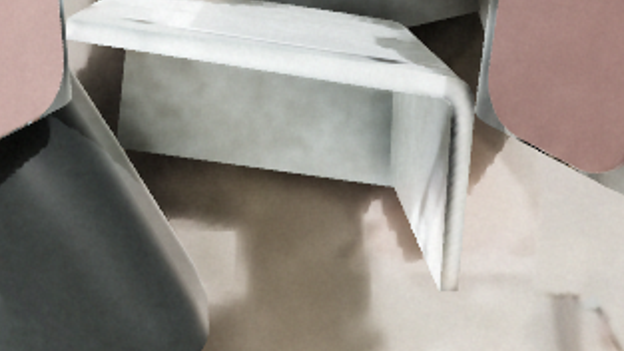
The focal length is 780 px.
### Between the spot at pixel column 547, row 8 and the spot at pixel column 507, row 222, what's closest to the camera? Format: JSON
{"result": "spot at pixel column 547, row 8"}

### What's the camera depth reading for the steel angle bracket seen at column 274, row 106 in cm? Format: JSON
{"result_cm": 20.7}

### Between the spot at pixel column 541, row 306 and the spot at pixel column 72, row 182, which is nearer the lens? Format: JSON
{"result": "spot at pixel column 72, row 182"}

### What's the distance from my viewpoint to the spot at pixel column 306, row 302 in cm? Format: JSON
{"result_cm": 22.7}

### What's the depth of the spot at pixel column 601, row 336 in this frame in cm? Format: JSON
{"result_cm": 23.2}

